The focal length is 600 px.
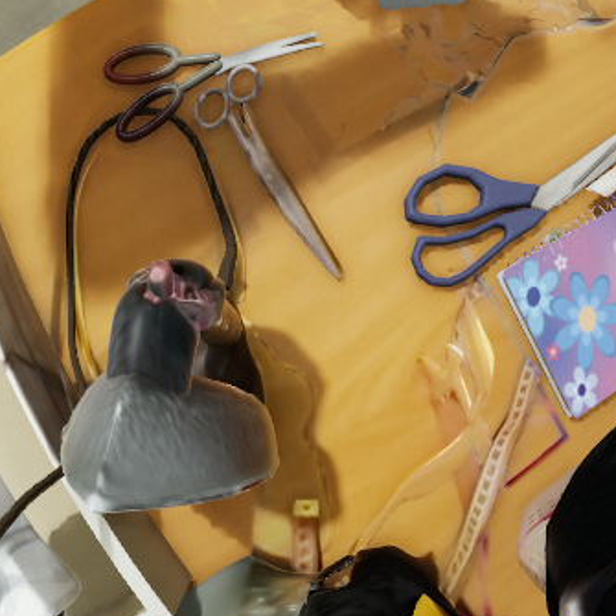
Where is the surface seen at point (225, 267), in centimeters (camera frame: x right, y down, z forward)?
(-6.2, -2.9, 44.2)

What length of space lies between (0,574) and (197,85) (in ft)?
1.271

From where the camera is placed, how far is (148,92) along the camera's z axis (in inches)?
18.34

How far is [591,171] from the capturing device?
0.465m

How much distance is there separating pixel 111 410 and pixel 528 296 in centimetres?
33.1

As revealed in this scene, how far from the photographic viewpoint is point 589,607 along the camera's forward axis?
23.6cm

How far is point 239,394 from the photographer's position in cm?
34.0

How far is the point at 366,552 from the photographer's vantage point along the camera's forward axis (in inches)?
17.16

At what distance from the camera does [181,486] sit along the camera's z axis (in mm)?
255

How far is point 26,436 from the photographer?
0.443m

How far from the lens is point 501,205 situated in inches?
17.95

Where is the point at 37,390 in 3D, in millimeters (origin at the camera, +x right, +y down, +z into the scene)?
(-189, 62, 388)

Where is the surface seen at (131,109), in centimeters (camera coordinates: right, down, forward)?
(-15.2, -15.6, 46.4)

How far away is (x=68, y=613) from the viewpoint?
430 mm
